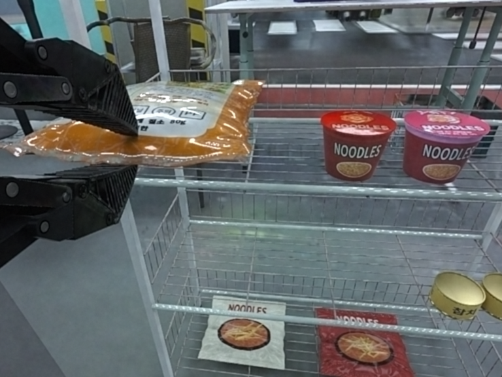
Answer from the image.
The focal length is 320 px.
**From the tips of the fingers, how far is it to the red container seen at x=454, y=134?
a) 7 inches
b) 29 inches
c) 14 inches**
c) 14 inches

